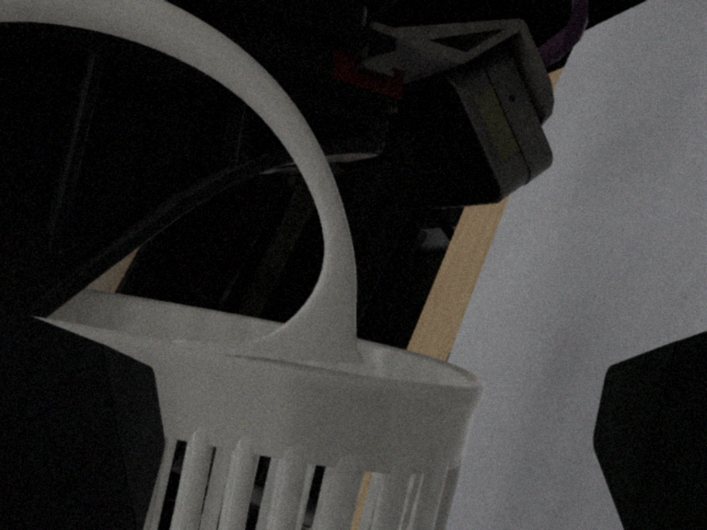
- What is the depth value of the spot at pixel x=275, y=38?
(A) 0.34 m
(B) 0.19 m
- (B) 0.19 m
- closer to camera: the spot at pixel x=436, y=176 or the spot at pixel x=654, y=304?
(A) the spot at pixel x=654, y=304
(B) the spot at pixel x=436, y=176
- (B) the spot at pixel x=436, y=176
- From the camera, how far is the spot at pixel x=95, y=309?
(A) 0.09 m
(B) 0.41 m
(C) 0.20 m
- (C) 0.20 m
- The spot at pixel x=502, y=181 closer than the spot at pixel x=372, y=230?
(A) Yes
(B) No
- (A) Yes
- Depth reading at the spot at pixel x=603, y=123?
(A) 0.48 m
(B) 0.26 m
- (A) 0.48 m
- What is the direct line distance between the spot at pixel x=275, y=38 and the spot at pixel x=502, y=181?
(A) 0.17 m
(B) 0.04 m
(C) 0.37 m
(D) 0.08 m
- (D) 0.08 m
